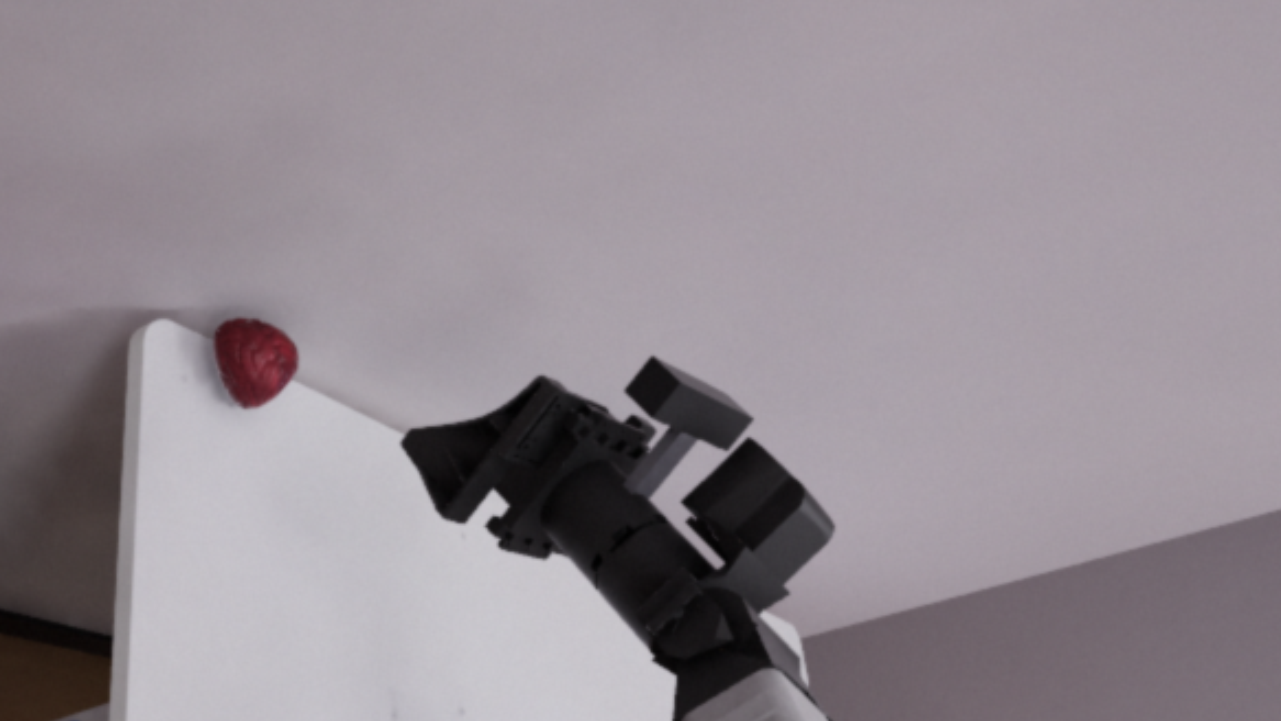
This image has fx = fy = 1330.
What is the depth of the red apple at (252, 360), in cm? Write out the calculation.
Physical size ≈ 7.0 cm
Opposite edges: (219, 327), (283, 391)
Size in pixels = √((283 - 219)² + (391 - 327)²) = 91 px
Depth = focal length × physical size / size in pixels = 1330 × 7.0 / 91 = 102.3 cm
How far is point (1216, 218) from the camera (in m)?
1.08
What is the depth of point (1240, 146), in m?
0.99
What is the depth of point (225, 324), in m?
1.04
